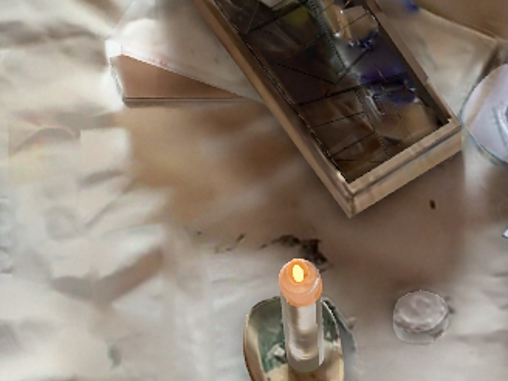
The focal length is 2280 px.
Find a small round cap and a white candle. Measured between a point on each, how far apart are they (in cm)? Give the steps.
Small round cap: at (429, 312), depth ≈ 143.0 cm
White candle: at (298, 333), depth ≈ 134.5 cm
Difference across the image ≈ 8.2 cm
Depth difference = 143.0 − 134.5 = 8.5 cm
Total distance = √(difference across the image² + depth difference²) = √(8.2² + 8.5²) = 11.8 cm
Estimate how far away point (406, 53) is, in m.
1.45
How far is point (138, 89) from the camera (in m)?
1.49
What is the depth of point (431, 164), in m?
1.46
